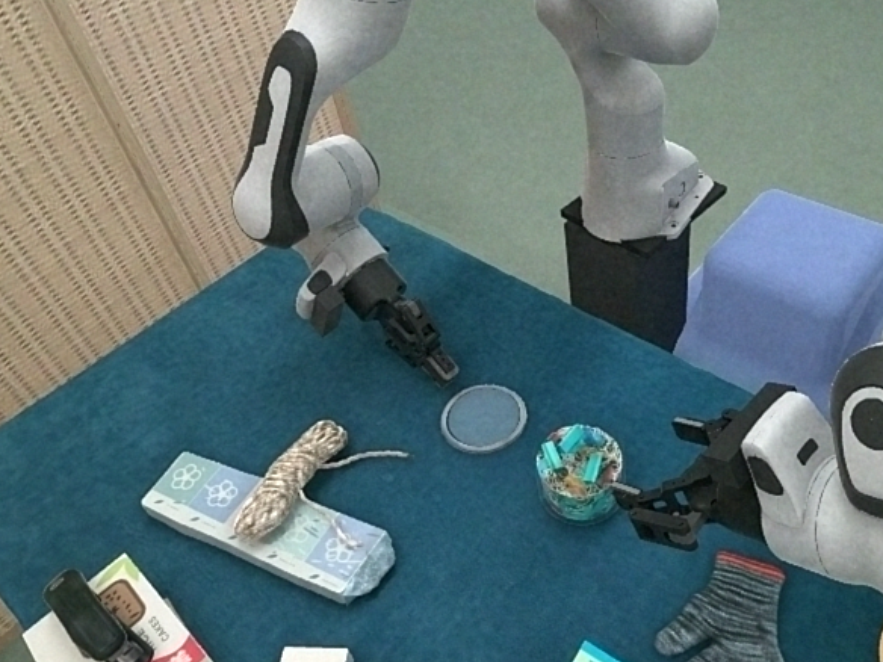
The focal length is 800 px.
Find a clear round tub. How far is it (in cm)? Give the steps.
Position in the image: (564, 455)
Edges: (573, 415), (588, 524)
Size in the image = √((588 - 573)² + (524 - 415)²) = 110 px
Physical size ≈ 11.5 cm
Depth = focal length · physical size / size in the image = 800 · 11.5 / 110 = 83.6 cm
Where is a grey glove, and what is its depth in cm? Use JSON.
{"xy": [720, 618], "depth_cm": 75.2}
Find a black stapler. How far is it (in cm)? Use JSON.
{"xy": [73, 600], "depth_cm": 74.0}
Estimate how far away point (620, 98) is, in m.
1.06
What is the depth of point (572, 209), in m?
1.25
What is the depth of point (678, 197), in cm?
120.7
